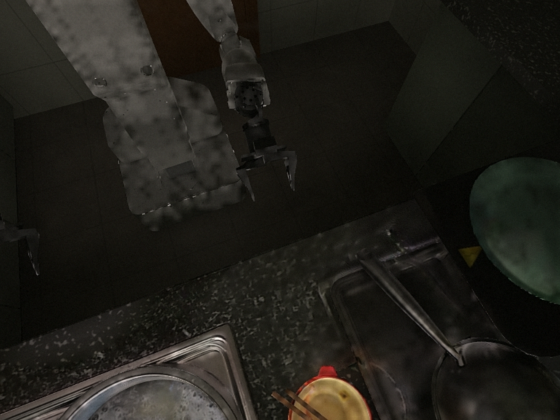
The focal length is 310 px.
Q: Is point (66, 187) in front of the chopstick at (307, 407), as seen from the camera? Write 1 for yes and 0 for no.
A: 0
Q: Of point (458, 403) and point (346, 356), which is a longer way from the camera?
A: Point (346, 356)
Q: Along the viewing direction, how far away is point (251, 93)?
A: 648 mm
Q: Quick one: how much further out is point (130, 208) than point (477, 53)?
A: 288 mm
